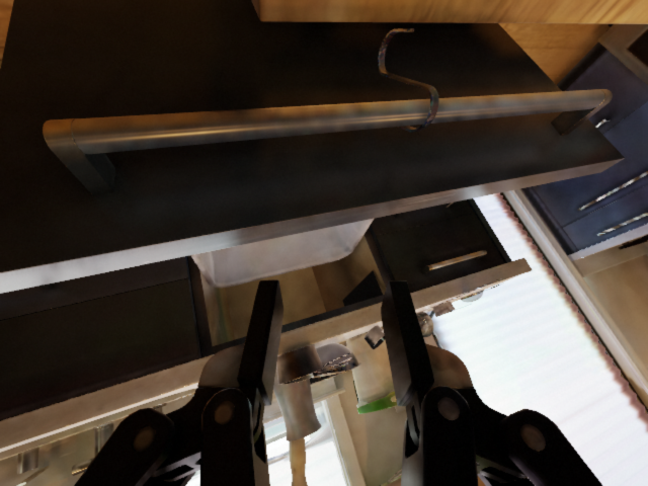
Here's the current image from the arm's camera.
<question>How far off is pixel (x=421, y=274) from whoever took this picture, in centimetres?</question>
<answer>Its depth is about 64 cm.</answer>
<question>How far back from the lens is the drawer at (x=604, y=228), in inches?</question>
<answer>The drawer at (x=604, y=228) sits about 56 in away.</answer>
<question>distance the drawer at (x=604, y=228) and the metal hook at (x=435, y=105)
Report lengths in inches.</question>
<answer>Close to 74 in.</answer>
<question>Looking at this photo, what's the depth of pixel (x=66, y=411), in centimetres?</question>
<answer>Pixel (x=66, y=411) sits about 41 cm away.</answer>
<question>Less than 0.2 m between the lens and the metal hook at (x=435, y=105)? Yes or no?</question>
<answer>yes</answer>
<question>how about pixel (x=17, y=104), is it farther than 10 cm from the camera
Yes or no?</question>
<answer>yes</answer>
